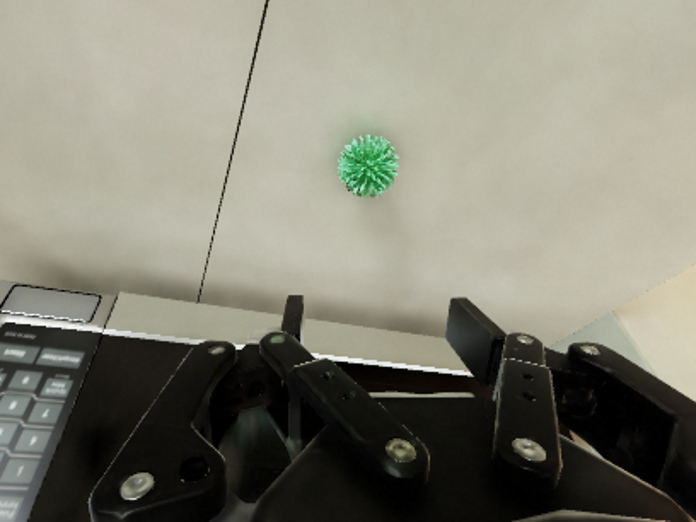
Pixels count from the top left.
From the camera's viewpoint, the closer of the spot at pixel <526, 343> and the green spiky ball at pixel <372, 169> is the spot at pixel <526, 343>.
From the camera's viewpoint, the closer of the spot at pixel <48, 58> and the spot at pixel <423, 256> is the spot at pixel <48, 58>.
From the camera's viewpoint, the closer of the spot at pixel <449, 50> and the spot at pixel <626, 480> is the spot at pixel <626, 480>.
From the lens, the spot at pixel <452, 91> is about 227mm away.
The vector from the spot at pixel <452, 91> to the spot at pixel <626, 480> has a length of 209mm.
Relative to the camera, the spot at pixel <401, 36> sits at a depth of 201mm.
